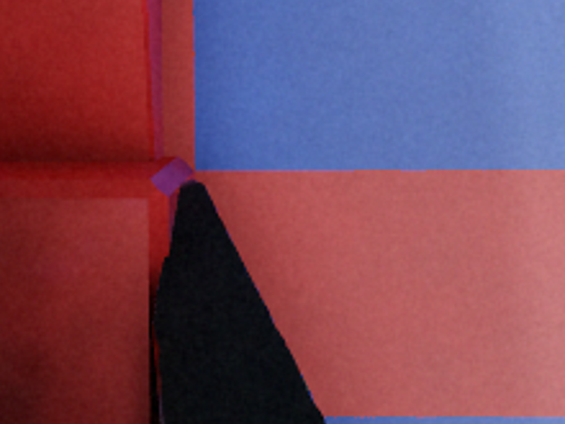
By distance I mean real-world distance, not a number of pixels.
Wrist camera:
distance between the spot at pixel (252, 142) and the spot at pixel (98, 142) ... 1 cm
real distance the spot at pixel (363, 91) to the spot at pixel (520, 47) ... 1 cm
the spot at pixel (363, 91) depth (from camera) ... 12 cm
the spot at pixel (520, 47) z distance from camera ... 12 cm
